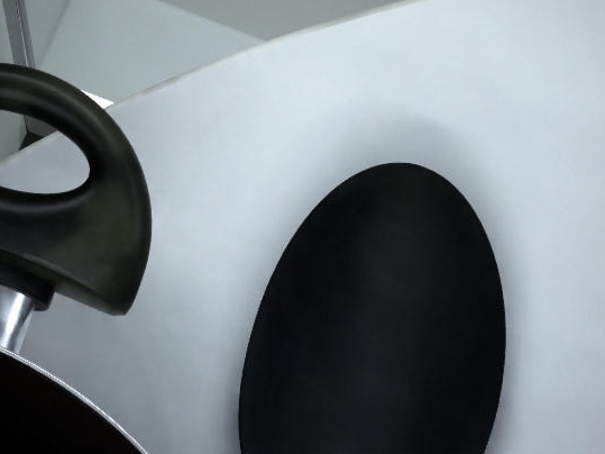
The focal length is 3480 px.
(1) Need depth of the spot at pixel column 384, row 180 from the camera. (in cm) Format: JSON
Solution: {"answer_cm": 96.3}
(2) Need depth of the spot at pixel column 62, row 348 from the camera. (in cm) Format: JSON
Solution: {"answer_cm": 98.9}
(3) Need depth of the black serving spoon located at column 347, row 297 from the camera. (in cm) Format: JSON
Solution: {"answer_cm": 97.7}
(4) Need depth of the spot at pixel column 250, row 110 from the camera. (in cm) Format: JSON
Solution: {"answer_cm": 101.1}
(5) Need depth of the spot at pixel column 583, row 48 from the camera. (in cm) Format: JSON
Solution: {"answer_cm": 101.8}
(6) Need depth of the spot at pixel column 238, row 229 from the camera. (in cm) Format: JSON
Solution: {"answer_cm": 100.0}
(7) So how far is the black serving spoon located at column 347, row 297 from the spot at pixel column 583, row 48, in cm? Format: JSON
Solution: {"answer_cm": 10.8}
